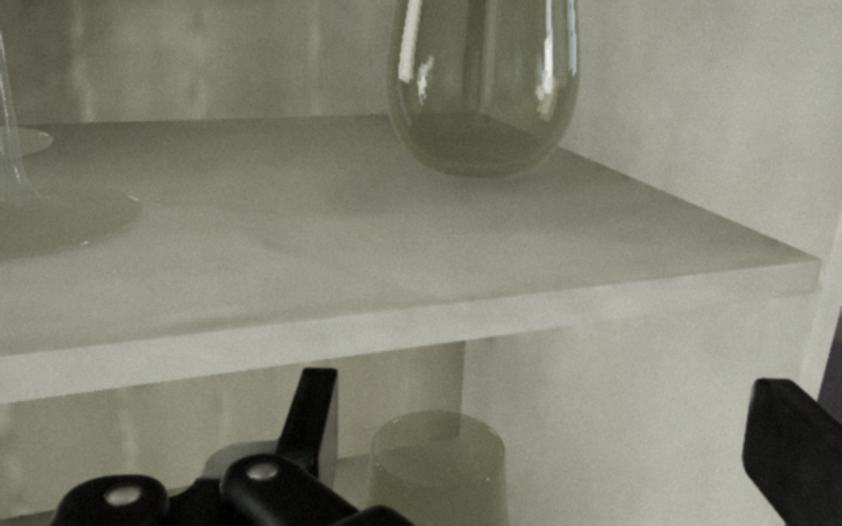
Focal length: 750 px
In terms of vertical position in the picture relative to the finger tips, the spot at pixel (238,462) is further down.
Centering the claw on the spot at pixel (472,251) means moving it 0.7cm to the left and 1.1cm up.
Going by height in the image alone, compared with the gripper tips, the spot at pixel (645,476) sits lower.
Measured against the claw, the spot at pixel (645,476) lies right.
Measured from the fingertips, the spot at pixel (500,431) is 35.0cm away.
